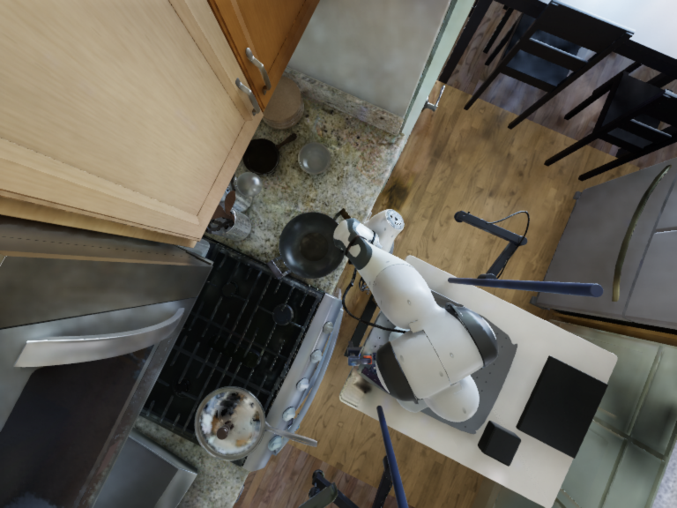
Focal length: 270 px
**Question:** Tell me how far into the scene point x=471, y=174 sits, measured from the camera. Tell me briefly.
**Answer:** Point x=471, y=174 sits 82.8 inches from the camera.

**Question:** between the small silver bowl at pixel x=312, y=160 and the lid at pixel x=235, y=436 which is further from camera
Use a full sentence.
**Answer:** Between the lid at pixel x=235, y=436 and the small silver bowl at pixel x=312, y=160, the one that lies farther from the camera is the small silver bowl.

**Question:** How far is the silver ladle at pixel x=249, y=186 from the black wok at pixel x=298, y=242? Use a full sentence.
**Answer:** The distance from the silver ladle at pixel x=249, y=186 to the black wok at pixel x=298, y=242 is 12.5 inches.

**Question:** Which one is closer up, the silver ladle at pixel x=249, y=186 or the grate at pixel x=185, y=431? Use a full sentence.
**Answer:** When the silver ladle at pixel x=249, y=186 and the grate at pixel x=185, y=431 are compared by distance to the camera, the closer is the silver ladle.

